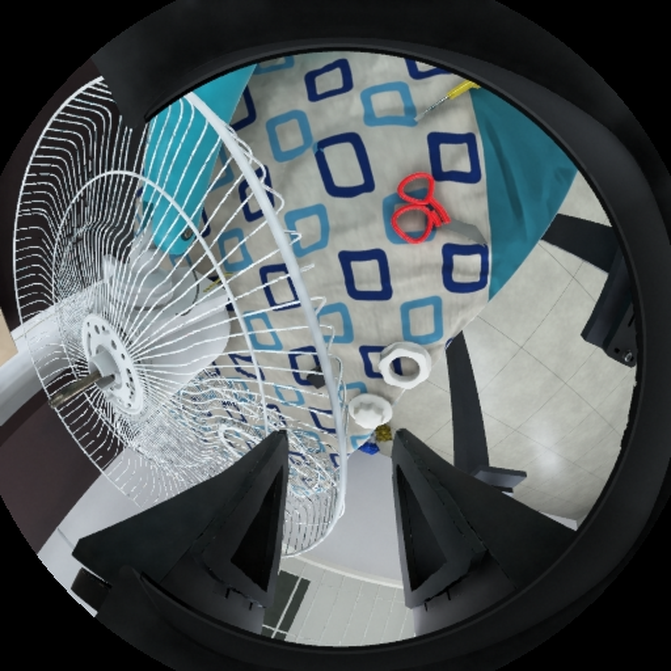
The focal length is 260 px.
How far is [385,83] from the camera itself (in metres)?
0.131

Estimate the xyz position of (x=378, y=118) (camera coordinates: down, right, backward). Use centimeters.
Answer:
(-17.8, 3.5, -15.5)

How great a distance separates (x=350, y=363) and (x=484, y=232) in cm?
19.5

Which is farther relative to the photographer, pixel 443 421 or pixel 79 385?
pixel 443 421

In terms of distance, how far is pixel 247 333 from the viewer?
0.134m

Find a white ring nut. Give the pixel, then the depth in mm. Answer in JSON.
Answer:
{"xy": [383, 361], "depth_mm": 258}

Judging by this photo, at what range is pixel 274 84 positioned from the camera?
14.8cm

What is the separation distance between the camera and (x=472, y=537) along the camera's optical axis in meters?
0.030

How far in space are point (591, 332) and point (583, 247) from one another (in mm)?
135

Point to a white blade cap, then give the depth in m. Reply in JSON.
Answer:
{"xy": [363, 404], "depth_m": 0.301}

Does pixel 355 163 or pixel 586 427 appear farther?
pixel 586 427

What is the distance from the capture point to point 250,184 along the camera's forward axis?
57mm

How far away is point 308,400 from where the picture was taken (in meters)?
0.339

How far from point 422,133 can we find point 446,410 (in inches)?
51.70

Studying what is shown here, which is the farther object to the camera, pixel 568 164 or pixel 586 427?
pixel 586 427

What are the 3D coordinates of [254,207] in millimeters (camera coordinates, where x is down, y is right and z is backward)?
(-126, -79, -222)

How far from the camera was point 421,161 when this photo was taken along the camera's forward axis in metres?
0.165

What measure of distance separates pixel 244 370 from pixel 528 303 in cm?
106.9

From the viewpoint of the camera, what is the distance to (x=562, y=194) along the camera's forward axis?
133mm

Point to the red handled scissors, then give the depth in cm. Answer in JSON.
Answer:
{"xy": [475, 232], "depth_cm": 17.4}
